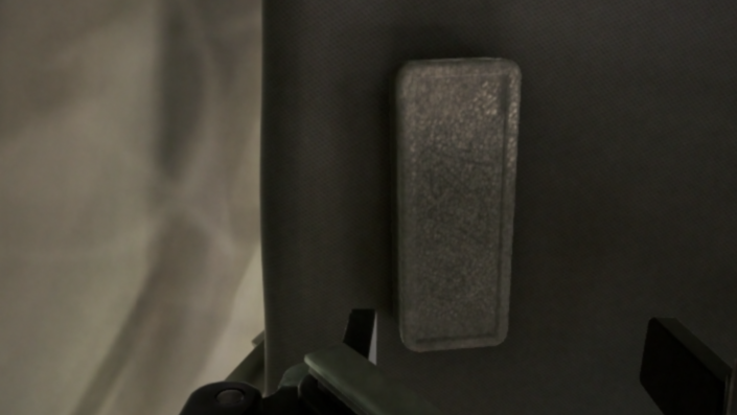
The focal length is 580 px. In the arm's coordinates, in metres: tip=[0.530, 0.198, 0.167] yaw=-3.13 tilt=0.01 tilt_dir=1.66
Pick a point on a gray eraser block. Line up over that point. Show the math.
Gray eraser block: at (439, 297)
Spot straight below the gripper: (471, 245)
Offset right in the picture ≈ -0.012 m
Offset up in the picture ≈ -0.025 m
Picture right, in the arm's axes = (cos(yaw), sin(yaw)) = (cos(-3.13), sin(-3.13)) = (-1.000, -0.012)
Picture up, in the arm's axes = (-sin(yaw), cos(yaw)) = (0.012, -1.000)
Move = offset right · picture right + offset up · picture up = -0.012 · (-1.000, -0.012) + (-0.025) · (0.012, -1.000) = (0.012, 0.025) m
New position = tip + move = (0.530, 0.198) + (0.012, 0.025) = (0.542, 0.223) m
Distance to move = √(0.012² + 0.025²) = 0.028 m
Already lined up (within 0.02 m)? 0.028 ≥ 0.02, so no
